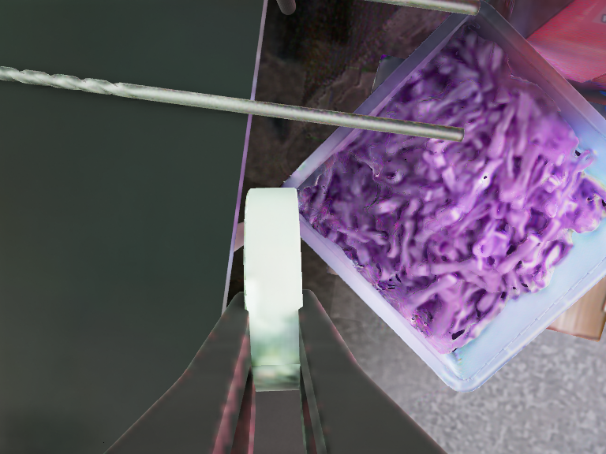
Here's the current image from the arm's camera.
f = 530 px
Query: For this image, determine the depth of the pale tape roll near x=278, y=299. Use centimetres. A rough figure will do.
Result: 10 cm
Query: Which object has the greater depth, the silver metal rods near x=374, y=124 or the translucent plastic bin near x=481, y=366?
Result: The translucent plastic bin
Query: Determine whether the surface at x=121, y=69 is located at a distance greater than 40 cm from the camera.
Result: No
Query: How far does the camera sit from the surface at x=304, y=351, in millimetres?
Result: 83 mm
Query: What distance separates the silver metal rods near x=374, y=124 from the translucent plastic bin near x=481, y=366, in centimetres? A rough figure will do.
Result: 43 cm
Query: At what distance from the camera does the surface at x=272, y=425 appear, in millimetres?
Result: 742 mm
